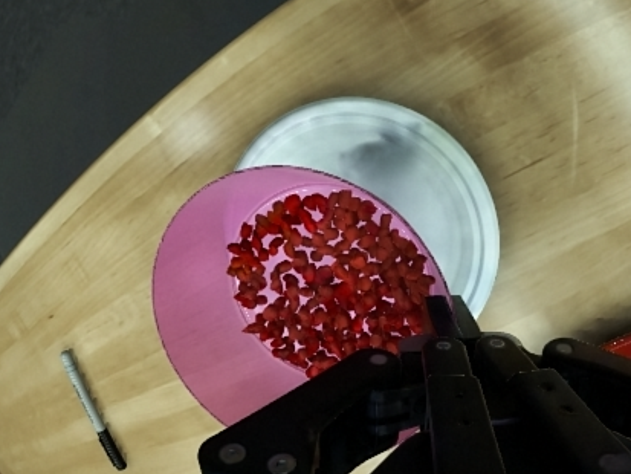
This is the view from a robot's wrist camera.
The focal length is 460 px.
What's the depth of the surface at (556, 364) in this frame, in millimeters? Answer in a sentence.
Measured from the camera, the surface at (556, 364) is 106 millimeters away.

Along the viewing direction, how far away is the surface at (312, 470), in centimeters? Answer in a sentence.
The camera sees the surface at (312, 470) at a depth of 7.8 centimeters.

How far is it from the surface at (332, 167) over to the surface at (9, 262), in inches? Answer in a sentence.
The 3D distance between the surface at (332, 167) and the surface at (9, 262) comes to 13.8 inches.

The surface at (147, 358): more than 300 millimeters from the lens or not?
yes

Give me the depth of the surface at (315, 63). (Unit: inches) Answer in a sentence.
Relative to the camera, the surface at (315, 63) sits at a depth of 9.9 inches.

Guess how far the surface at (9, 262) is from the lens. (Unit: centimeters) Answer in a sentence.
The range from the camera to the surface at (9, 262) is 39.2 centimeters.

